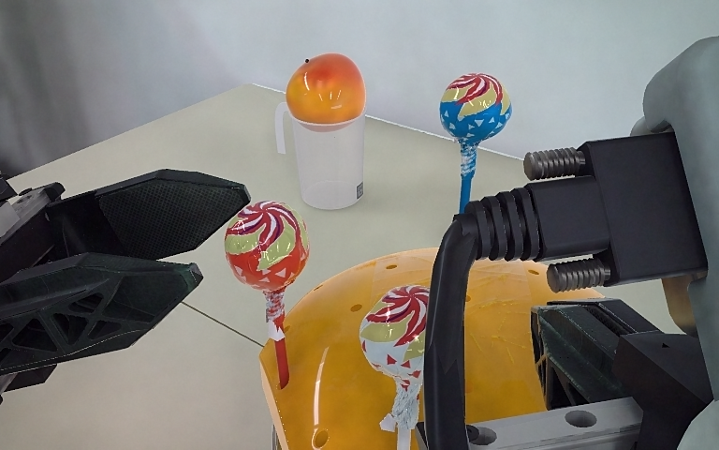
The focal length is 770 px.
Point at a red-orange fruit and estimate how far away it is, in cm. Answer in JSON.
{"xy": [315, 99], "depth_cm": 71.6}
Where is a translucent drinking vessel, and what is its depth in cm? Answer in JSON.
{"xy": [319, 166], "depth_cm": 75.4}
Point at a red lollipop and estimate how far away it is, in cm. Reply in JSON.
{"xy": [261, 258], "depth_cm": 22.2}
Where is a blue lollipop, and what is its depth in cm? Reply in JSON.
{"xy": [470, 103], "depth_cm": 26.0}
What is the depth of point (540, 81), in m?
0.83
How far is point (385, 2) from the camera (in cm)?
92.1
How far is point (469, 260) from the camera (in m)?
0.11
